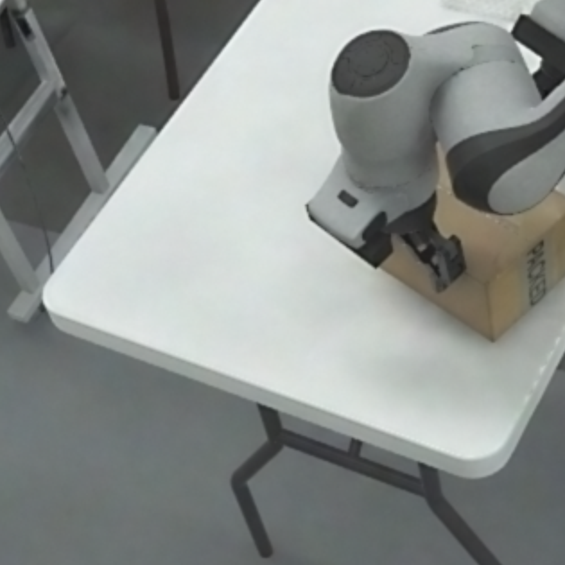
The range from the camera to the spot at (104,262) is 1.72 m.
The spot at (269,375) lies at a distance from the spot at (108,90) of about 1.67 m.
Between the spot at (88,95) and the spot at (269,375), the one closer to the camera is the spot at (269,375).
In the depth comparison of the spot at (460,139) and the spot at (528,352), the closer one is the spot at (460,139).
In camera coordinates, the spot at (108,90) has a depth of 3.11 m.
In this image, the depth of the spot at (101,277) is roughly 1.71 m.
